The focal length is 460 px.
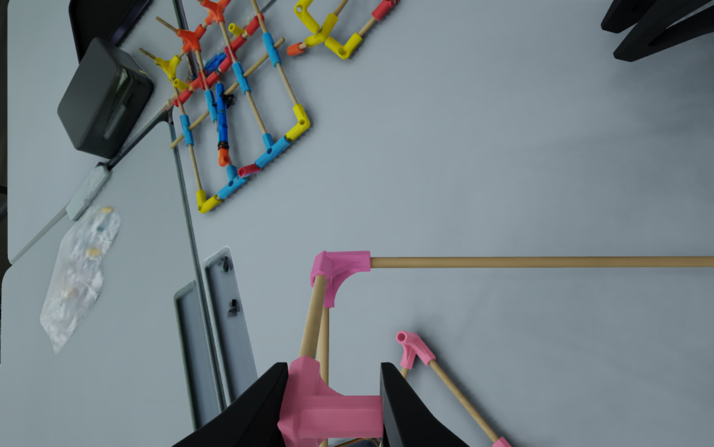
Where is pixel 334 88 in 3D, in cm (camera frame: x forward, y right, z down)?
(42.7, -2.0, -12.4)

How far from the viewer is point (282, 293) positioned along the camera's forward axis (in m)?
0.414

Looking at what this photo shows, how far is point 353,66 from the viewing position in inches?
16.51

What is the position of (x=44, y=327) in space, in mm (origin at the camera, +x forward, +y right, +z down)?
(648, -435, 145)

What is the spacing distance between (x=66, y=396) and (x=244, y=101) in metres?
0.435

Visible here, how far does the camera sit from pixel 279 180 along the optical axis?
44.5 centimetres

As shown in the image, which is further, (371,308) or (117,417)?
(117,417)

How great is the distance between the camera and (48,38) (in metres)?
0.872

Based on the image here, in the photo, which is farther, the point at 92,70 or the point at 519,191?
the point at 92,70

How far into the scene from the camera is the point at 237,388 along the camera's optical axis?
0.431m

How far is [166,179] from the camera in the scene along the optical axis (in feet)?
1.818

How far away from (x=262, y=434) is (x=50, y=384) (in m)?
0.672

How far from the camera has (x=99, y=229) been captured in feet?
1.981

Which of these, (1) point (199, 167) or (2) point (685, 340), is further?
(1) point (199, 167)

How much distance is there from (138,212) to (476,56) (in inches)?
17.28

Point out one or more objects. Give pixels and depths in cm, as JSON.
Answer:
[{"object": "wooden stick", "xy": [413, 261], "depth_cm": 20.1}, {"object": "dark grey box", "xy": [123, 91], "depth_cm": 58.9}, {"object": "pale green rectangular block", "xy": [91, 190], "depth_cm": 63.8}, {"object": "clear bag", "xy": [70, 279], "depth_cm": 61.5}]

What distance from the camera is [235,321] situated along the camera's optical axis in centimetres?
45.0

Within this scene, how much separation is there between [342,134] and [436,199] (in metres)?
0.114
